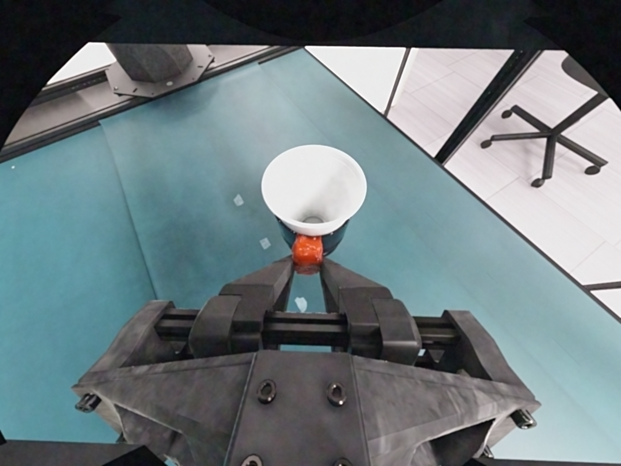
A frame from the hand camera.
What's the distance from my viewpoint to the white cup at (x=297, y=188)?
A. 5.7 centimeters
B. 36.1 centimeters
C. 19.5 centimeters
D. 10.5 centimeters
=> C
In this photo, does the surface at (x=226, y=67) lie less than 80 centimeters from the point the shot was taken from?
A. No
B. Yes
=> B
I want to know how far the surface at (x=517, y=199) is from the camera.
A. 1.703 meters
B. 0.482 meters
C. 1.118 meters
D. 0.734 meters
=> C
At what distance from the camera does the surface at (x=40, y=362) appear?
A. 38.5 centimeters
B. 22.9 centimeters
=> B
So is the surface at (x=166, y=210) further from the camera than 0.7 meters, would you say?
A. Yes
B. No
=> B
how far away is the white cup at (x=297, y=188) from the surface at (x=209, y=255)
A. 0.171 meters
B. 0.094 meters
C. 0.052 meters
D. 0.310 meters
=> A
